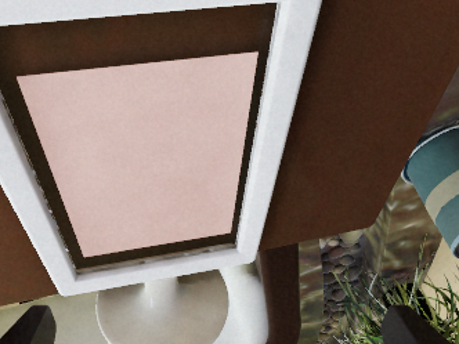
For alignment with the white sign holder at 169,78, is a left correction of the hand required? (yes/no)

Yes

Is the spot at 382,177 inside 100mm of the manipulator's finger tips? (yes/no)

No

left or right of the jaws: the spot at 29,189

Left

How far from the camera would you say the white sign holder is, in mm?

138mm

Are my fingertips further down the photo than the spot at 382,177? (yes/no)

Yes

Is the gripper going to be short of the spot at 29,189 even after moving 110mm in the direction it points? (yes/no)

No

